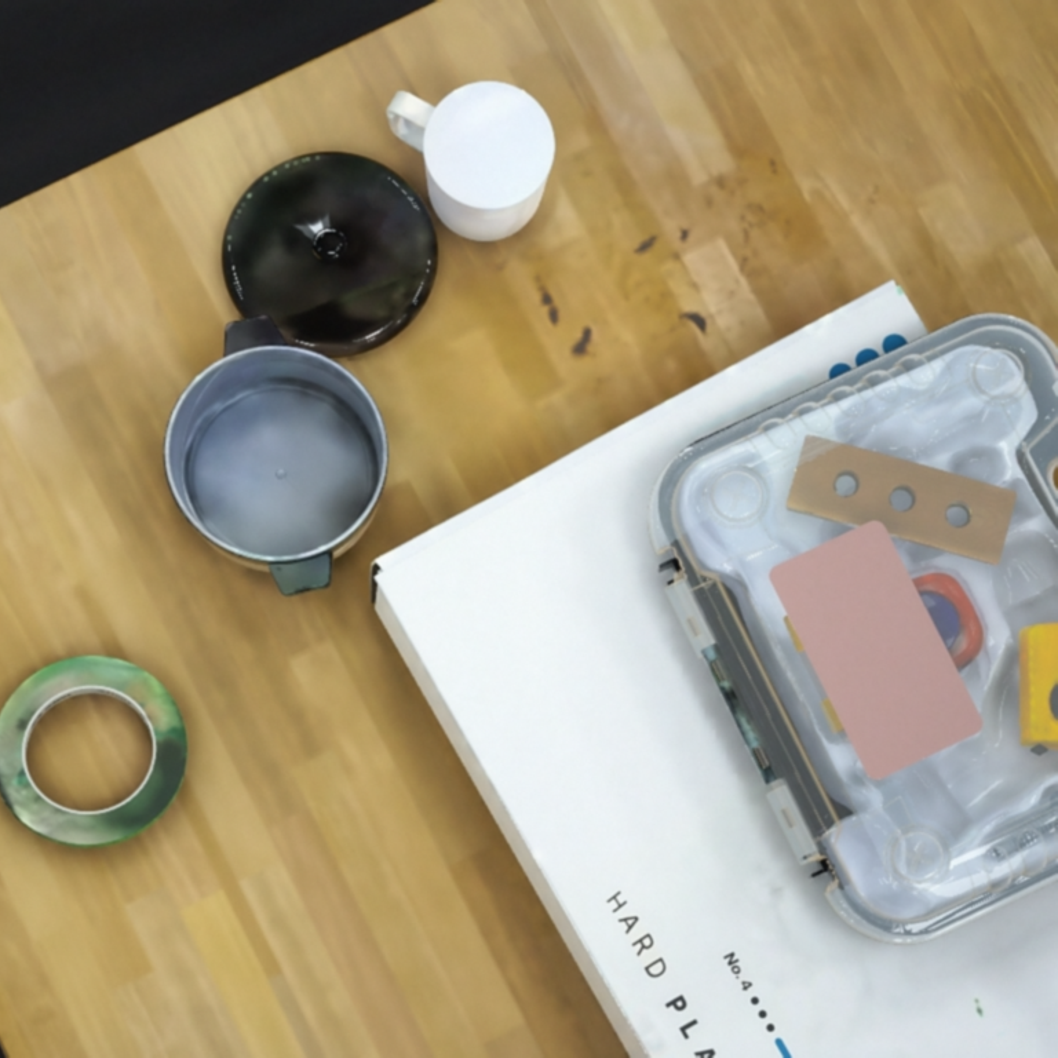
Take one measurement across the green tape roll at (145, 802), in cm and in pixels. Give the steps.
Physical size ≈ 10.7 cm
Opposite edges: (88, 655), (88, 847)
Apparent size = 847 − 655 = 192 px
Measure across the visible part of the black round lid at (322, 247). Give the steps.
Physical size ≈ 12.3 cm
Opposite edges: (235, 204), (426, 300)
Apparent size = √((426 − 235)² + (300 − 204)²) = 214 px
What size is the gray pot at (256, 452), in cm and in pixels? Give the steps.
Physical size ≈ 12.8 cm
Opposite edges: (181, 392), (371, 519)
Apparent size = √((371 − 181)² + (519 − 392)²) = 229 px
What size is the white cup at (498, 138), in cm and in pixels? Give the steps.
Physical size ≈ 7.5 cm
Opposite edges: (427, 177), (545, 114)
Apparent size = √((545 − 427)² + (177 − 114)²) = 134 px
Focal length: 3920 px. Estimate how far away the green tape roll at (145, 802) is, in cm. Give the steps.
Distance = focal length × physical size / apparent size = 3920 × 10.7 / 192 = 218.5 cm
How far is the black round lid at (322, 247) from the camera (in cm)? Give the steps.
Distance = focal length × physical size / apparent size = 3920 × 12.3 / 214 = 225.3 cm
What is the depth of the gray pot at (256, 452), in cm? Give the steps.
Distance = focal length × physical size / apparent size = 3920 × 12.8 / 229 = 219.1 cm
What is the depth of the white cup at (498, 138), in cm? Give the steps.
Distance = focal length × physical size / apparent size = 3920 × 7.5 / 134 = 219.4 cm
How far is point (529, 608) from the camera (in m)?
2.096
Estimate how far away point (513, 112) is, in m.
2.182
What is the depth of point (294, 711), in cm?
220.0
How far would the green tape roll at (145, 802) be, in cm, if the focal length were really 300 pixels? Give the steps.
Distance = focal length × physical size / apparent size = 300 × 10.7 / 192 = 16.7 cm
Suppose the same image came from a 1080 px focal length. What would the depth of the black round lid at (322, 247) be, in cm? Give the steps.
Distance = focal length × physical size / apparent size = 1080 × 12.3 / 214 = 62.1 cm
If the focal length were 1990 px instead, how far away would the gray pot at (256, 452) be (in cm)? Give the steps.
Distance = focal length × physical size / apparent size = 1990 × 12.8 / 229 = 111.2 cm
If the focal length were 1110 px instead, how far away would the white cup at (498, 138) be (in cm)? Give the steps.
Distance = focal length × physical size / apparent size = 1110 × 7.5 / 134 = 62.1 cm
